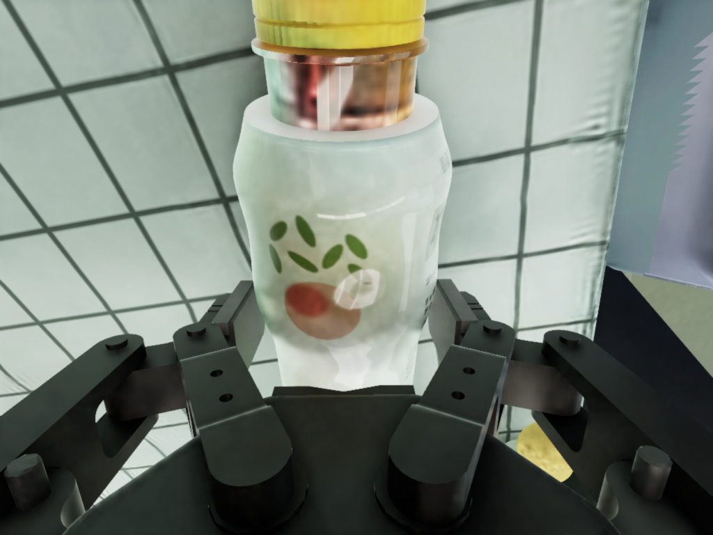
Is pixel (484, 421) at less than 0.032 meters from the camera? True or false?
False.
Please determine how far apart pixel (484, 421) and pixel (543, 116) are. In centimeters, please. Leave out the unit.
10.8
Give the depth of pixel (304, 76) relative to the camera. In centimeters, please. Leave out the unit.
8.6
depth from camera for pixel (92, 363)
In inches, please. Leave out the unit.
3.8
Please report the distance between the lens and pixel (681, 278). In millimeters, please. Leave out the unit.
384
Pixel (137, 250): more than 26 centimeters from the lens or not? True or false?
False.
